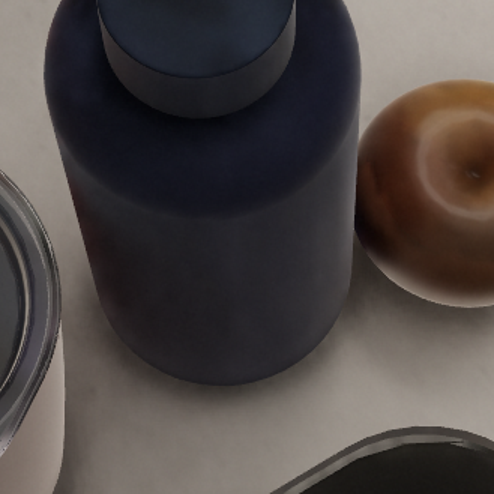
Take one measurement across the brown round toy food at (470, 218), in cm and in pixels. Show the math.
Physical size ≈ 6.3 cm
Edge pixels: (466, 307), (478, 79)
Size in pixels = √((478 - 466)² + (307 - 79)²) = 228 px
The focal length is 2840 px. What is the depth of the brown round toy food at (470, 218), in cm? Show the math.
Depth = focal length × physical size / size in pixels = 2840 × 6.3 / 228 = 78.5 cm
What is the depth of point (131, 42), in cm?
60.1
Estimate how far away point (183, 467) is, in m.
0.797
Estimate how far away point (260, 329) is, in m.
0.748
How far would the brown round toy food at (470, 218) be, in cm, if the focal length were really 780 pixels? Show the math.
Depth = focal length × physical size / size in pixels = 780 × 6.3 / 228 = 21.6 cm
